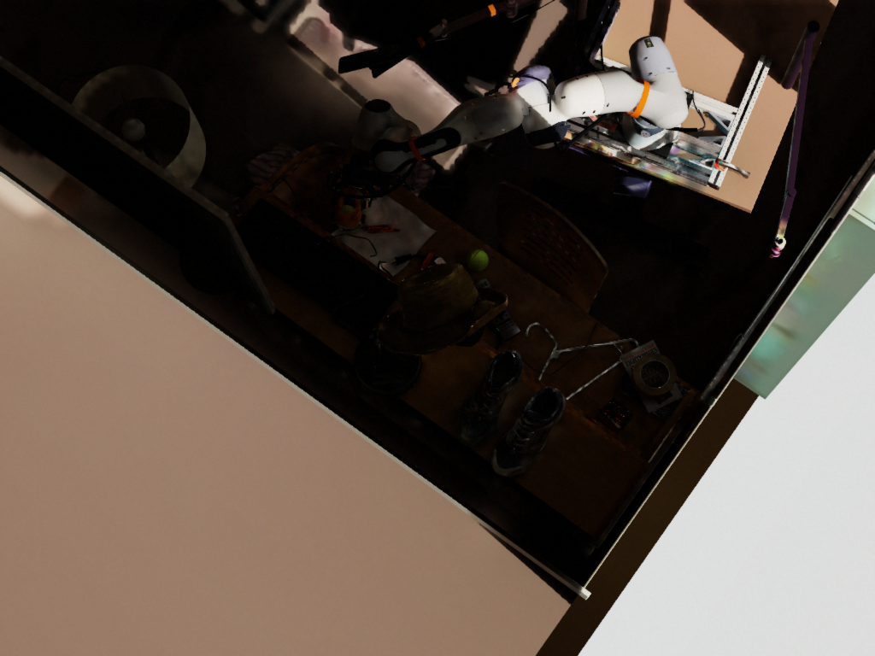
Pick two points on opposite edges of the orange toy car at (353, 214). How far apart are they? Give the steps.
Physical span ~ 9.5 cm
Edge pixels: (332, 213), (365, 215)
Apparent span = sqrt((365 - 332)**2 + (215 - 213)**2) = 33 px
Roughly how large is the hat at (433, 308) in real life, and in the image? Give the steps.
Physical span ~ 25.9 cm
Edge pixels: (379, 341), (474, 285)
Apparent span = sqrt((474 - 379)**2 + (341 - 285)**2) = 110 px
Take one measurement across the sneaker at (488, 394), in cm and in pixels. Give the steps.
Physical span ~ 26.2 cm
Edge pixels: (463, 444), (512, 349)
Apparent span = sqrt((512 - 463)**2 + (444 - 349)**2) = 107 px
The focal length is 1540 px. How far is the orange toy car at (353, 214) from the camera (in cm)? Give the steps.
Distance = focal length * physical span / apparent span = 1540 * 9.5 / 33 = 443.3 cm
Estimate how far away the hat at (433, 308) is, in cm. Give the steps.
Distance = focal length * physical span / apparent span = 1540 * 25.9 / 110 = 362.6 cm
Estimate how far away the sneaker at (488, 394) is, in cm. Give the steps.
Distance = focal length * physical span / apparent span = 1540 * 26.2 / 107 = 377.1 cm
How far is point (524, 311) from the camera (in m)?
4.342
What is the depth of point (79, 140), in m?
3.382
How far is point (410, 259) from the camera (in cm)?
437.7
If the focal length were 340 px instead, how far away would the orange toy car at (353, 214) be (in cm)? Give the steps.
Distance = focal length * physical span / apparent span = 340 * 9.5 / 33 = 97.9 cm
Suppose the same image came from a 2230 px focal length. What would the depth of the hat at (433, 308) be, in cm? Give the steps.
Distance = focal length * physical span / apparent span = 2230 * 25.9 / 110 = 525.1 cm
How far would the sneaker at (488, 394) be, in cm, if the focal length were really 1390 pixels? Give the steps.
Distance = focal length * physical span / apparent span = 1390 * 26.2 / 107 = 340.4 cm
